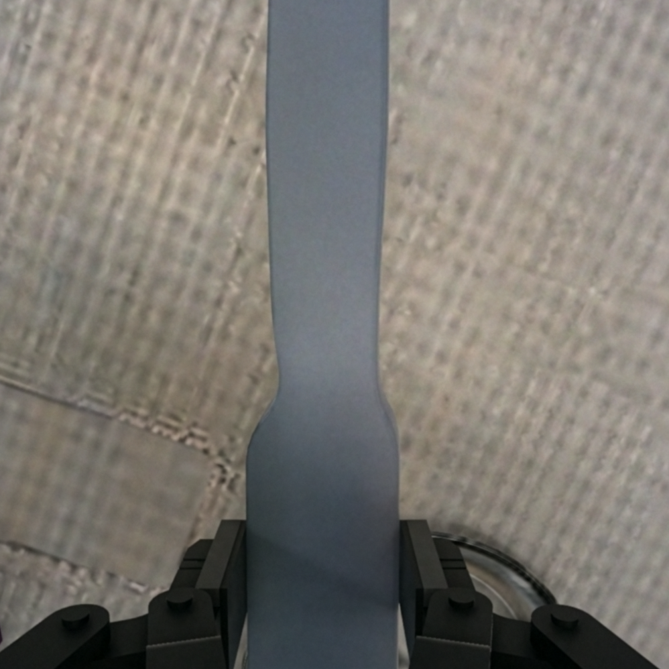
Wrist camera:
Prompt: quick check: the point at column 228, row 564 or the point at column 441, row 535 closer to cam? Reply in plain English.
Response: The point at column 228, row 564, it seems.

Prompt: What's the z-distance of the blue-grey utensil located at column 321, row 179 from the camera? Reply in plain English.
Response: Close to 16.1 cm.

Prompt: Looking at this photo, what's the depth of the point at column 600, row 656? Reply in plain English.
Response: The depth is 12.2 cm.

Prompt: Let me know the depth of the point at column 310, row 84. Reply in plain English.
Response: Depth: 15.8 cm.

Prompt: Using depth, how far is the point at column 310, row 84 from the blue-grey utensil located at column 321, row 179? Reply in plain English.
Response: My estimate is 2.1 cm.

